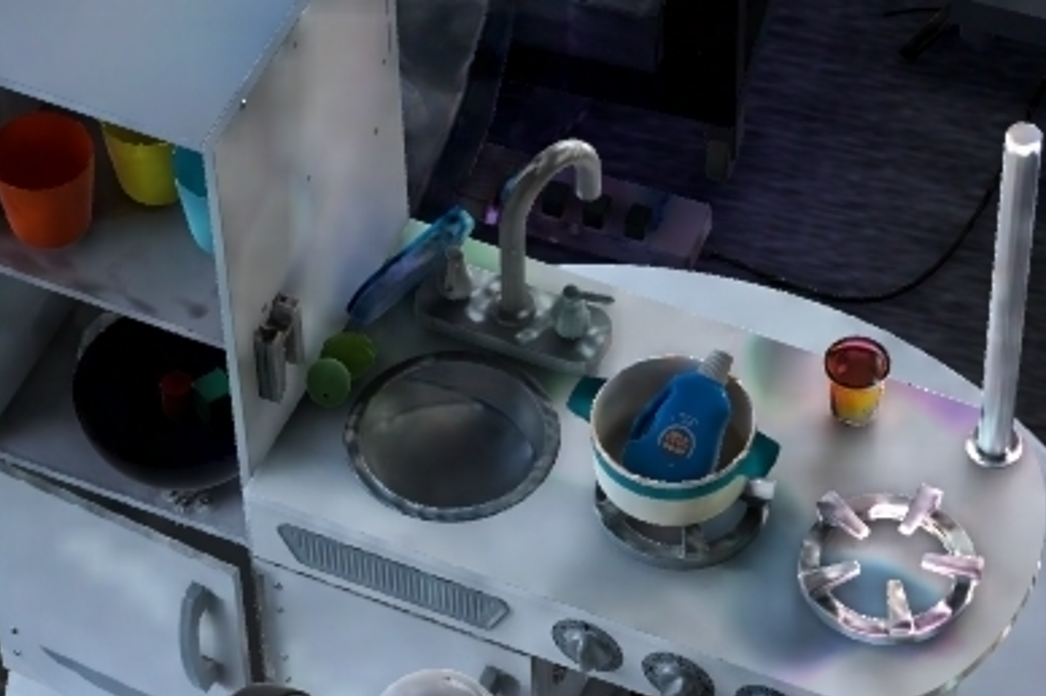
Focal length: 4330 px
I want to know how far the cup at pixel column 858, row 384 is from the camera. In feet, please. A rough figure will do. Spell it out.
Eleven feet.
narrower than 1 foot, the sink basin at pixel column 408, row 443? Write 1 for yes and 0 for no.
1
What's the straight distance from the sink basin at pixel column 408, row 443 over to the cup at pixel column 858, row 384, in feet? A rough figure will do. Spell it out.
One foot.
